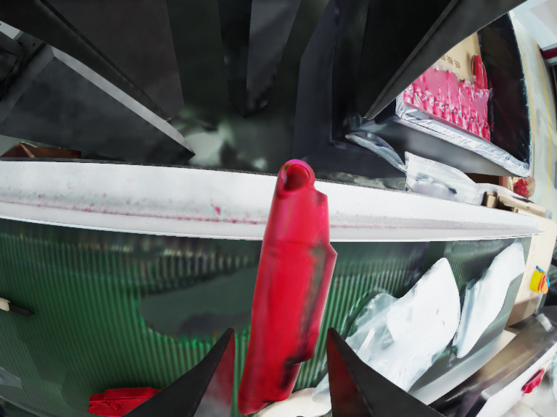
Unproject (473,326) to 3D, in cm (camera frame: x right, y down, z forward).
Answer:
(32.1, 19.4, 27.9)

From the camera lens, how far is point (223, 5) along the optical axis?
1.410ft

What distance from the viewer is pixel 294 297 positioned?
0.087 metres

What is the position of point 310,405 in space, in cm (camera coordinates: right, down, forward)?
(3.8, 23.3, 22.2)

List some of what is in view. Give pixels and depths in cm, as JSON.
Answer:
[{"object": "metal conveyor rail", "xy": [123, 188], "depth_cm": 15.2}]

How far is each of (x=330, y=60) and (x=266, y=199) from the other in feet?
2.267

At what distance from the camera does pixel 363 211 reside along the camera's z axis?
8.21 inches

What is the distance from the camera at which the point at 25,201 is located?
124 millimetres

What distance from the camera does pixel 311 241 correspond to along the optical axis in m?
0.090

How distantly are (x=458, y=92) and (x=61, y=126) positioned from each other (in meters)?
0.885

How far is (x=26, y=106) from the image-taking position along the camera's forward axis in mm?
182

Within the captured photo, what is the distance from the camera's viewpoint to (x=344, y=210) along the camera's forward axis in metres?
0.203

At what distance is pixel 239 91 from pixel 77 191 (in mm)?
881

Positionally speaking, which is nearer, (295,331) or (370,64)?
(370,64)

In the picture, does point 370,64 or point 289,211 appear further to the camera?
point 289,211

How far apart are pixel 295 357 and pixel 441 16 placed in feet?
0.365

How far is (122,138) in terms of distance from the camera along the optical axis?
1.630 ft

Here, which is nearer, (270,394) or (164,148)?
(270,394)
